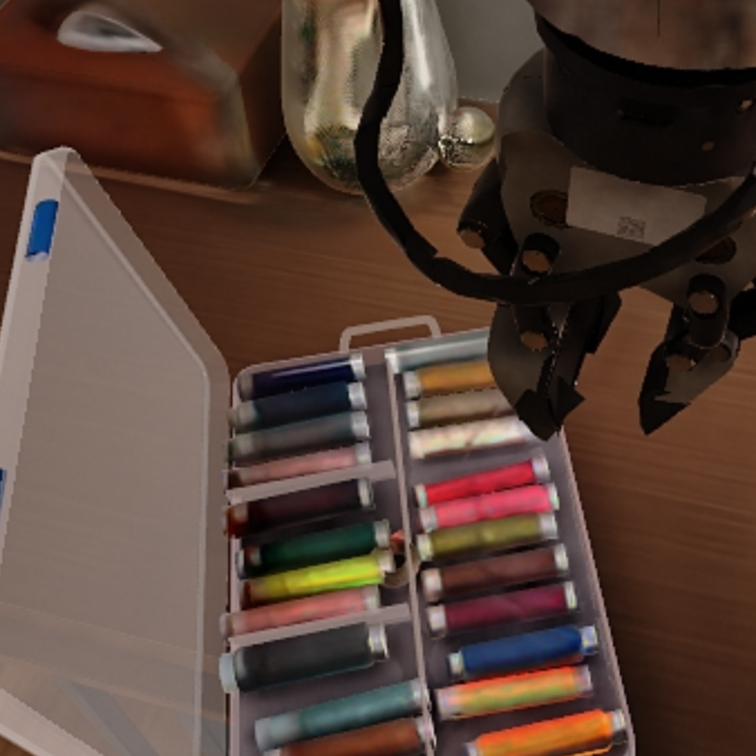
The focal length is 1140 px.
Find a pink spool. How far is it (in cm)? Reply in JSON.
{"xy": [443, 515], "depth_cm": 50.3}
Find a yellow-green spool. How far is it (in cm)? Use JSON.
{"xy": [287, 582], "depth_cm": 48.5}
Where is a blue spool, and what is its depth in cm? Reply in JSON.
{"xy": [508, 658], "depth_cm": 45.5}
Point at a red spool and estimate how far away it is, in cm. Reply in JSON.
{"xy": [484, 484], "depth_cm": 51.5}
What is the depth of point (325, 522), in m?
0.52
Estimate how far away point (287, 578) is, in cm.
48.7
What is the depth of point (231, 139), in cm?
68.4
